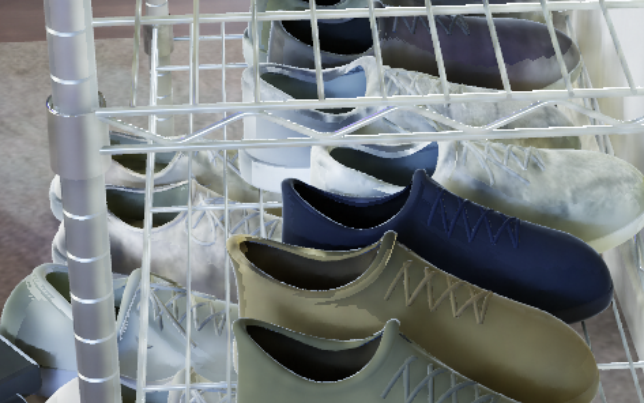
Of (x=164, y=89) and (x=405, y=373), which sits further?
(x=164, y=89)

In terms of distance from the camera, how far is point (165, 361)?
1639 mm

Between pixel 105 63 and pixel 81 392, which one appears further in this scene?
pixel 105 63

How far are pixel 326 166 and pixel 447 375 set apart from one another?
258 millimetres

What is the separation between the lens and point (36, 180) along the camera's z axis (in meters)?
1.980

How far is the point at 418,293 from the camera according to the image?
141.2cm

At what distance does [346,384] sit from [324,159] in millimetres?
257

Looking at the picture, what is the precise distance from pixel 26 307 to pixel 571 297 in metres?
0.466

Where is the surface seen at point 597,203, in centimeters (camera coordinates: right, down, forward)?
(21.7, 0.2, 156.8)

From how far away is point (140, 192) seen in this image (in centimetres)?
184.8

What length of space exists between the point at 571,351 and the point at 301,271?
209mm

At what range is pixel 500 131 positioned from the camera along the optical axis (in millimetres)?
961

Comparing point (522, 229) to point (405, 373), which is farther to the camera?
point (522, 229)

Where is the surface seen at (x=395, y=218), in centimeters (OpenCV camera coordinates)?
(5.5, 1.3, 148.4)

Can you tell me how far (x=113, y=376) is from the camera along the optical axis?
103.1 cm

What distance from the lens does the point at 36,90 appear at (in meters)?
2.127

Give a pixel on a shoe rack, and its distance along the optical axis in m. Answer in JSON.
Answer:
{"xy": [71, 143], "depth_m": 0.944}

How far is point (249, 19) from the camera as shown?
102.5cm
